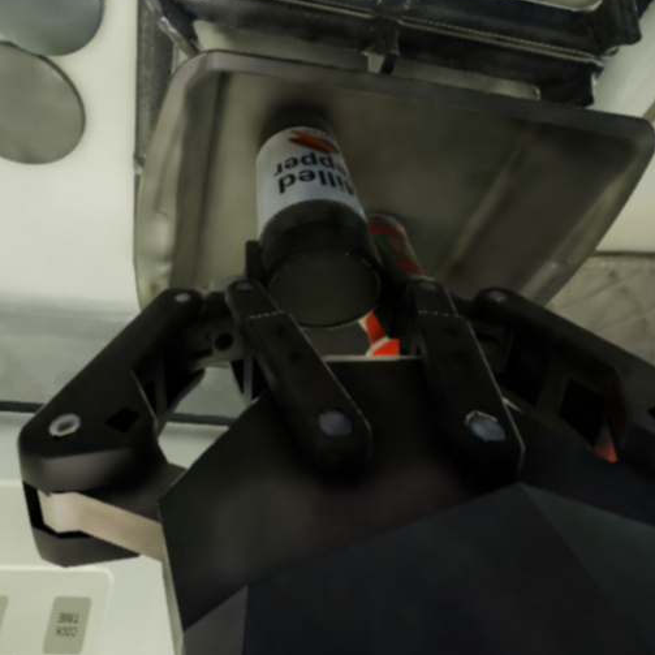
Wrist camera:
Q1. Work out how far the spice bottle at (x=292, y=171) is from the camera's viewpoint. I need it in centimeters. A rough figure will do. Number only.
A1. 15

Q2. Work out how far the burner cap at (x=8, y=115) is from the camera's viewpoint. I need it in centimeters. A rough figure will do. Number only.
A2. 18

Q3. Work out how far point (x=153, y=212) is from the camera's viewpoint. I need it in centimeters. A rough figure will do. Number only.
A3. 17

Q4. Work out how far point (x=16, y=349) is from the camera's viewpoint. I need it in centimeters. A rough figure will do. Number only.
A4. 31

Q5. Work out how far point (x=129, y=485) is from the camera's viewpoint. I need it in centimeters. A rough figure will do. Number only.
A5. 8

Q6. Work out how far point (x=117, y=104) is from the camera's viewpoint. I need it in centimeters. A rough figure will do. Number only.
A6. 19

